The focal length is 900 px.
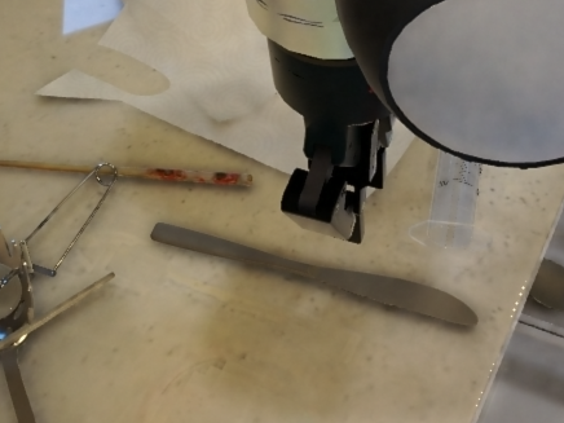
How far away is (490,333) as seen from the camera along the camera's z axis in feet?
1.867

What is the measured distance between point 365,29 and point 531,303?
558 mm

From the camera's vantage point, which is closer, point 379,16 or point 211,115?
point 379,16

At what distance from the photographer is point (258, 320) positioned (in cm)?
58.9

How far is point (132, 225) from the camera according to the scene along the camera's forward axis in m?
0.641

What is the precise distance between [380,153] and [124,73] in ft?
0.918

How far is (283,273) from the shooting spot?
1.991 ft

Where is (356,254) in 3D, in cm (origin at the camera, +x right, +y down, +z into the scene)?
(4.9, 2.9, 61.0)

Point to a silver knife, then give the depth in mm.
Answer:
(433, 303), 577 mm

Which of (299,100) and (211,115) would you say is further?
(211,115)

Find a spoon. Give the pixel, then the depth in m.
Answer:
(549, 285), 0.761 m

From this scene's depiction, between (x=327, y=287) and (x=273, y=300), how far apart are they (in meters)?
0.037

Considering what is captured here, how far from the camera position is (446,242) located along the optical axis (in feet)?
1.995

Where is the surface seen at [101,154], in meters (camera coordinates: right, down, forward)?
(-0.138, -0.044, 0.681)

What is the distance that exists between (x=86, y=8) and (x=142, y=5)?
0.200ft

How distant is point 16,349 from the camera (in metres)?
0.562

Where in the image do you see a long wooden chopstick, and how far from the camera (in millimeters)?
[1, 344], 574 millimeters

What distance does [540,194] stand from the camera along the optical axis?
2.039 ft

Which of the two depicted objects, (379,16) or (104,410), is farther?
(104,410)

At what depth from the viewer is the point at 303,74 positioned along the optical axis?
1.335ft
